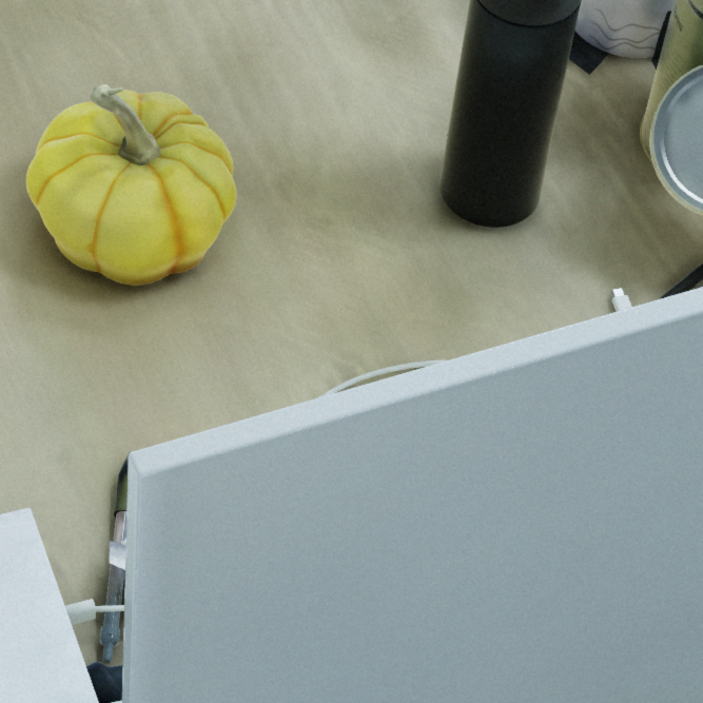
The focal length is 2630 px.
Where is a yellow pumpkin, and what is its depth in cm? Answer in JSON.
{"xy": [123, 194], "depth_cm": 157.0}
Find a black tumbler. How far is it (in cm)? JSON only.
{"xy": [511, 56], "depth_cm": 153.0}
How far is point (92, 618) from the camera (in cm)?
144.3
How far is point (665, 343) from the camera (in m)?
1.02
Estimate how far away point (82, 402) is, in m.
1.56
